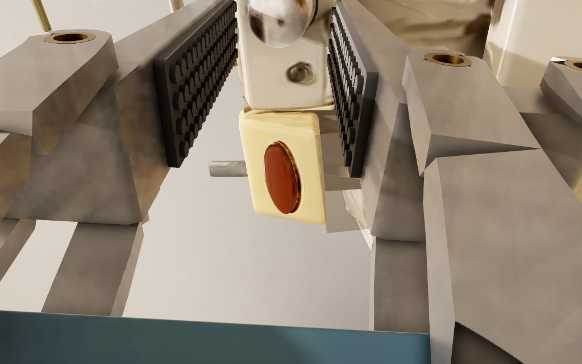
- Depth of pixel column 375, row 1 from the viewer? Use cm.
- approx. 15 cm
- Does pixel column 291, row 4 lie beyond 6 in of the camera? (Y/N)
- N
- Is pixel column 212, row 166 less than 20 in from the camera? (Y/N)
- Y
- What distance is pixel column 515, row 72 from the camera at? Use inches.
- approx. 5 in
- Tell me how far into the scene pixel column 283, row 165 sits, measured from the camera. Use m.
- approx. 0.18 m
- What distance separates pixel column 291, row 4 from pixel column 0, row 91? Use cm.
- approx. 9 cm
